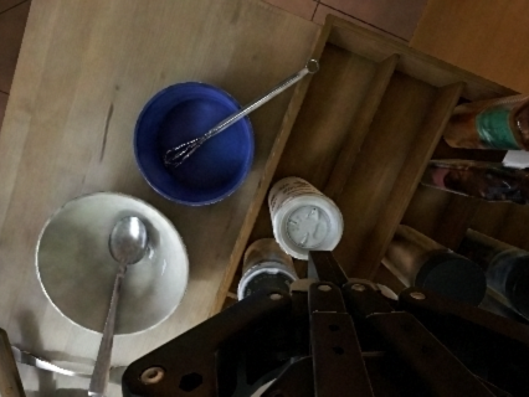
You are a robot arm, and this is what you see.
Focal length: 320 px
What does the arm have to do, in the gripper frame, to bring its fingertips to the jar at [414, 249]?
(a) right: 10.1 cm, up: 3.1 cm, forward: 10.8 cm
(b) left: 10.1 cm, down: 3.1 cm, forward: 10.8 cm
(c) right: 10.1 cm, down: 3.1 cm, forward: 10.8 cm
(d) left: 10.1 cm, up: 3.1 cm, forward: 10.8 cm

c

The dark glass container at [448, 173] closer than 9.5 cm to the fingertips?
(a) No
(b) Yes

a

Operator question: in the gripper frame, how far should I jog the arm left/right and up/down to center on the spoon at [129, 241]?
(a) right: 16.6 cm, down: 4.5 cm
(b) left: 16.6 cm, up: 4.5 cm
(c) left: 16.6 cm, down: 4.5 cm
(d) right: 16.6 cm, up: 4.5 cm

c

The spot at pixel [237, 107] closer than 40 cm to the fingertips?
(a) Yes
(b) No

a

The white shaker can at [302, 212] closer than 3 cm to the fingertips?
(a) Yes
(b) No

b

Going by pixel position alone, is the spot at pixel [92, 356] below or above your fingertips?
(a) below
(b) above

a

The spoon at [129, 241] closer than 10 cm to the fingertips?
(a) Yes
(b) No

b

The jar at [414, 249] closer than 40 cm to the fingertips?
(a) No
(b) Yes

b

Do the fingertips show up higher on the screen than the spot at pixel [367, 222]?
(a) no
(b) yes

a

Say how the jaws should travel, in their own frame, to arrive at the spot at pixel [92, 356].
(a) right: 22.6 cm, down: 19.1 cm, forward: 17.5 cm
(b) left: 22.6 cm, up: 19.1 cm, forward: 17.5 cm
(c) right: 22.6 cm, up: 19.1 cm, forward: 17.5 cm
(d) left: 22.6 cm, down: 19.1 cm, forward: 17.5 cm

d

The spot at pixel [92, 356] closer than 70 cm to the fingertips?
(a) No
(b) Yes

b

